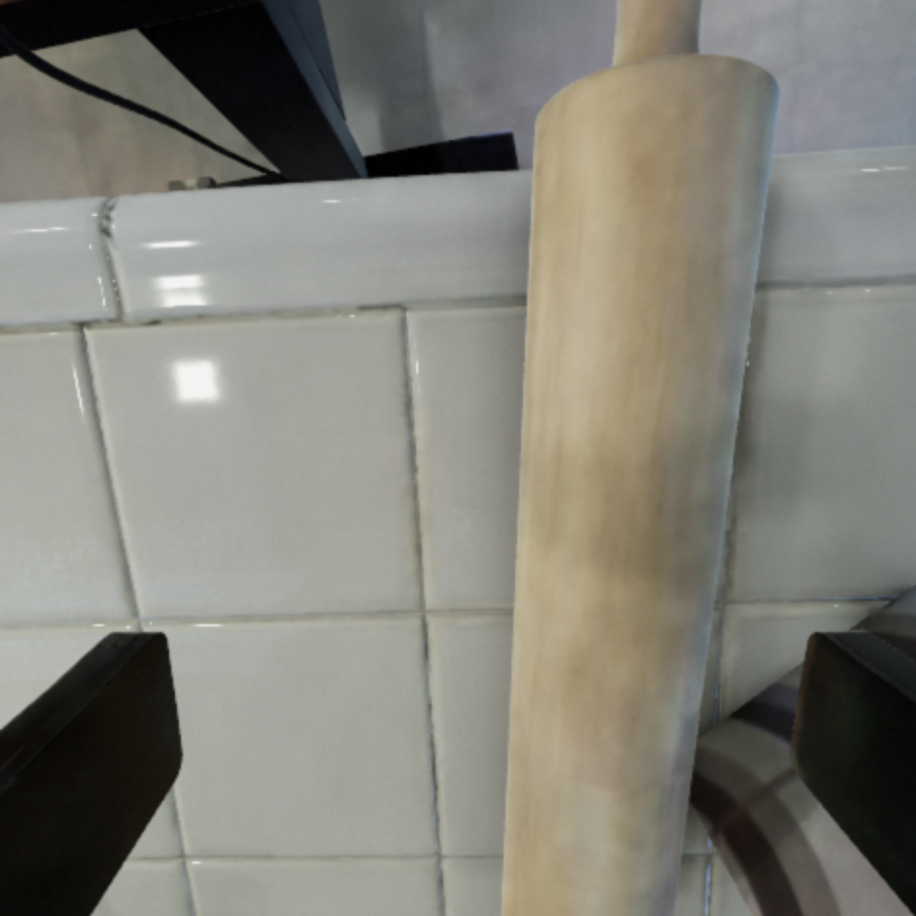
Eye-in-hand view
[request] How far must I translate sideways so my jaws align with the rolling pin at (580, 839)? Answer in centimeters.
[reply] Right 3.3 cm.
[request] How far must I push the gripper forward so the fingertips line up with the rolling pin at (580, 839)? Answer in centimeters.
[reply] 4.6 cm.
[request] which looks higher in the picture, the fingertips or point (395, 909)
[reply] The fingertips.
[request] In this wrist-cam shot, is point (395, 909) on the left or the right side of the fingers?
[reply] Left.
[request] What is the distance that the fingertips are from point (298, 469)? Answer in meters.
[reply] 0.120 m.
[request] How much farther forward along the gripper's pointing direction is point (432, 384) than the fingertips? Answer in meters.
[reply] 0.104 m.
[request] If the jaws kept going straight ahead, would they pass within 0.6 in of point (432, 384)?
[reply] No.
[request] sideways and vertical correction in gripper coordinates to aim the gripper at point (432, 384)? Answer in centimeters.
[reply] Left 0.9 cm; up 3.2 cm.
